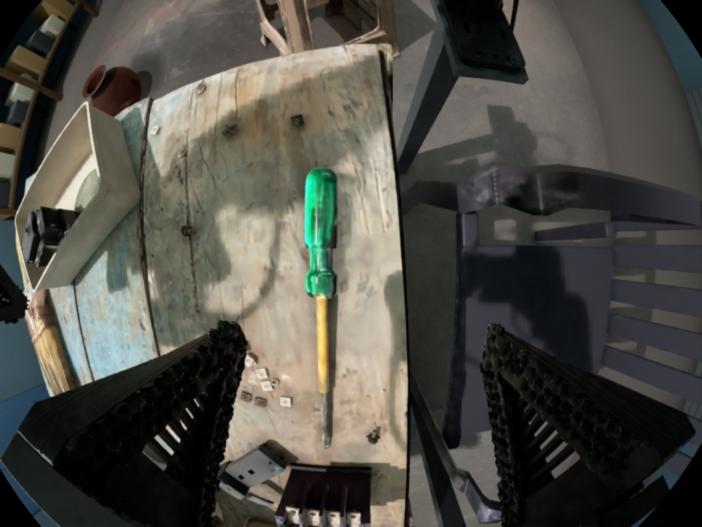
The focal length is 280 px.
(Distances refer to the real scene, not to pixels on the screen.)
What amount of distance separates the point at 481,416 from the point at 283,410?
1.463ft

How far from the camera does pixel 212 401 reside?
7.5 centimetres

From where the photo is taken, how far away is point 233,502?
23.4 centimetres

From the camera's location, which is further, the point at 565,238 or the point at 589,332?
the point at 565,238

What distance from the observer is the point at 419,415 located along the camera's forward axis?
760 millimetres

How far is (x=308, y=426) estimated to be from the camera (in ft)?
0.728

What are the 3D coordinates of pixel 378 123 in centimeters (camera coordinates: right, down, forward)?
(2.2, -11.3, 20.6)

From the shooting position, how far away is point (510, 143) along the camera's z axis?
845 mm

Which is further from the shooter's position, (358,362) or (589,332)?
(589,332)

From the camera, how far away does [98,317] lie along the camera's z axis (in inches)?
9.06

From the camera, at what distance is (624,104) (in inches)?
30.88

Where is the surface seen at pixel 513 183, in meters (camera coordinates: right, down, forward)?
(0.199, -0.098, 0.293)

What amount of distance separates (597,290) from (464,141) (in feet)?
2.131

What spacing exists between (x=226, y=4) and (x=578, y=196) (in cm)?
161.1

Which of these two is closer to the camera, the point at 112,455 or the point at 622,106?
the point at 112,455

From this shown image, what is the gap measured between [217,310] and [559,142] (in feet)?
4.088

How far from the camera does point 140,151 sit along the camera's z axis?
218mm

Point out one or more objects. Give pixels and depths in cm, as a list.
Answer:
- armchair (579,296): 44.6 cm
- green handled screwdriver (319,285): 19.0 cm
- cream rectangular container (92,138): 16.0 cm
